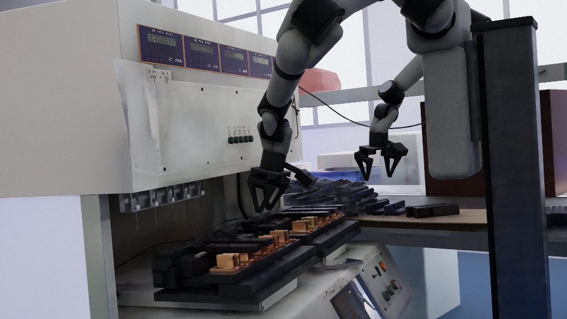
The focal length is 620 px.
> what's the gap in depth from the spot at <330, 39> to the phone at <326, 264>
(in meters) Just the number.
0.5
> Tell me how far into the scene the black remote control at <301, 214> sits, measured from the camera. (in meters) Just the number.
1.8
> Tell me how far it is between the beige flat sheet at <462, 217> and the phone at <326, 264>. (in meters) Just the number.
0.6
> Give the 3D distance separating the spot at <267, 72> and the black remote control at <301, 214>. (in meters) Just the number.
0.4
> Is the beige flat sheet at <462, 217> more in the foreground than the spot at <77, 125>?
no
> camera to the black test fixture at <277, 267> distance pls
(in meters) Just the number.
1.3
